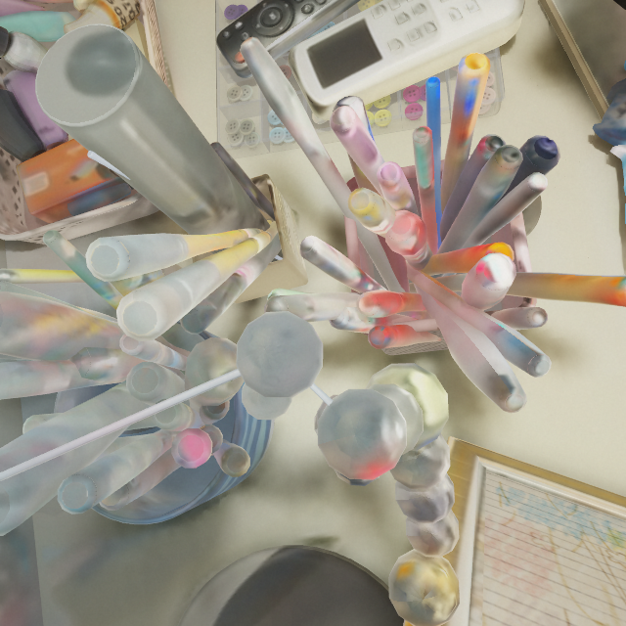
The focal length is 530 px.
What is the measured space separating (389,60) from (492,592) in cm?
28.6

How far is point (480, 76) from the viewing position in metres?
0.182

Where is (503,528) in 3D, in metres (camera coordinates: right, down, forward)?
(0.083, 0.094, 0.231)

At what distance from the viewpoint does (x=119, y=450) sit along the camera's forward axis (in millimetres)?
158

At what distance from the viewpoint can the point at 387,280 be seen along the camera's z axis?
28.4 cm

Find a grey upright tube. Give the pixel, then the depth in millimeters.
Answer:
(114,82), 173 millimeters

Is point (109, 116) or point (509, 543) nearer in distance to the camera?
point (109, 116)

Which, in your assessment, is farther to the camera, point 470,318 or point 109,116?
point 470,318

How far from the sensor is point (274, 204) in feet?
1.012

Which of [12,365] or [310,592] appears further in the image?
[310,592]

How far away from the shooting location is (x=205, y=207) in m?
0.247

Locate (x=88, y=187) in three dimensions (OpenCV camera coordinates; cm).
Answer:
(-15.8, -8.8, 37.1)

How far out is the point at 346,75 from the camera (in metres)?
0.326

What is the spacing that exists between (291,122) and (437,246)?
13.3 cm

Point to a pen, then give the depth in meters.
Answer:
[481, 360], 0.175 meters

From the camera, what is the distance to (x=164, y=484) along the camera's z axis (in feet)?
1.126

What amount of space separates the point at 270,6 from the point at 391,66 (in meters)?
0.105

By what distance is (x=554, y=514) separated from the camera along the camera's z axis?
0.255m

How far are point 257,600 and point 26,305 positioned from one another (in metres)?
0.214
